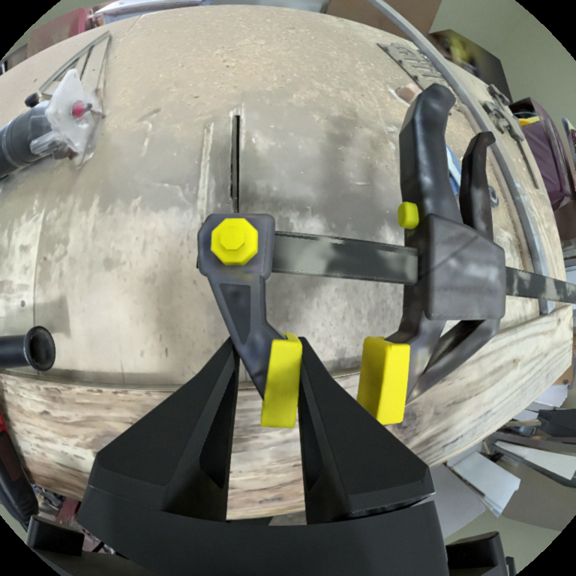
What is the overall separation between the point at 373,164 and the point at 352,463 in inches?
11.43

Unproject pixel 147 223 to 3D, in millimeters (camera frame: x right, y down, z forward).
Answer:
(-130, -59, 204)

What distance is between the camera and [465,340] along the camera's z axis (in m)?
0.097

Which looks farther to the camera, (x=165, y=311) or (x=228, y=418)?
(x=165, y=311)

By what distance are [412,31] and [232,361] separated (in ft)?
2.435

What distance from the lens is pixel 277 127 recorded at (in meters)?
0.239

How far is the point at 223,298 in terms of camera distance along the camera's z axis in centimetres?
8.9

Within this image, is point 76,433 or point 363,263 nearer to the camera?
point 363,263

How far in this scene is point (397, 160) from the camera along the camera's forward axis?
26.3 centimetres

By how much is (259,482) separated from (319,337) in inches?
5.70

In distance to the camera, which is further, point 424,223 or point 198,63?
point 198,63

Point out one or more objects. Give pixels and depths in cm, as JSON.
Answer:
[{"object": "white board", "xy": [484, 481], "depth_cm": 95.3}, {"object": "long grey metal bar", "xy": [535, 241], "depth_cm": 28.8}, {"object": "dusty bar clamp", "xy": [518, 134], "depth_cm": 34.1}, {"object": "flat ridged ornament", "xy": [406, 61], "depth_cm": 30.6}]

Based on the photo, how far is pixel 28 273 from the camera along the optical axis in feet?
0.562

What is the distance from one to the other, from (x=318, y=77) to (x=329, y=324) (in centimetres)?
32.4

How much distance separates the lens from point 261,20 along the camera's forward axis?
266mm

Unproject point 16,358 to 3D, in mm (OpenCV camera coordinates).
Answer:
(-215, 56, 111)

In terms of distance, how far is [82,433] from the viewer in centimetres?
15.0

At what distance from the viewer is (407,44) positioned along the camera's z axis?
1.090ft
